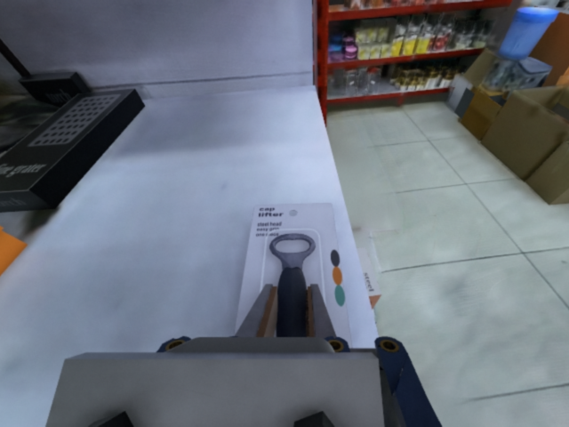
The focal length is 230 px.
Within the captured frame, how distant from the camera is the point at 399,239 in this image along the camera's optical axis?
1.251 meters

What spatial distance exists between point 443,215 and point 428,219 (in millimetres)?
104

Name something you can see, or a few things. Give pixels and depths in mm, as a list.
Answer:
- open cardboard box (555, 136): 1199 mm
- black grater box (23, 184): 270 mm

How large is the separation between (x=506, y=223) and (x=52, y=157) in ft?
6.103

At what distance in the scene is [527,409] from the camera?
29.47 inches

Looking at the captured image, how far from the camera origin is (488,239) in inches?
46.46

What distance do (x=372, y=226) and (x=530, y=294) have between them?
795mm

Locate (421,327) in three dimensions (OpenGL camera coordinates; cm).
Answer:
(62.4, -51.3, -96.0)

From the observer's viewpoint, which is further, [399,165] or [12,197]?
[399,165]

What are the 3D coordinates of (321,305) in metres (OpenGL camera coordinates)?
(0.019, -0.046, -0.110)

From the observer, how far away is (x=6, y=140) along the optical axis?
1.130ft

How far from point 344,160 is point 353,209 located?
1.670 ft

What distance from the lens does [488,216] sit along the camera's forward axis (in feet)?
4.179

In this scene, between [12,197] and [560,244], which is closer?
[12,197]

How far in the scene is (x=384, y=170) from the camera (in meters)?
1.632

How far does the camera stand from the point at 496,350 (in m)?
0.869

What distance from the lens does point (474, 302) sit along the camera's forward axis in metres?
0.992
